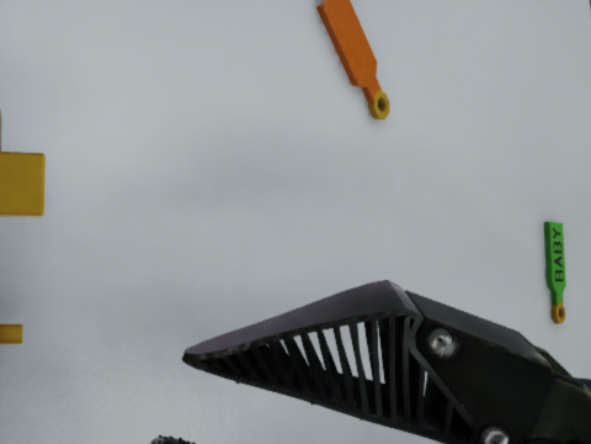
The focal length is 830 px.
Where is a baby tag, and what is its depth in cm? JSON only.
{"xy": [554, 249], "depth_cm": 55.0}
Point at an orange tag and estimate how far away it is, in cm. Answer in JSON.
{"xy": [361, 72], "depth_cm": 40.0}
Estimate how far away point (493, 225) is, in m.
0.498
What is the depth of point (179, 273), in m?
0.311
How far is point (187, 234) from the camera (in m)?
0.315
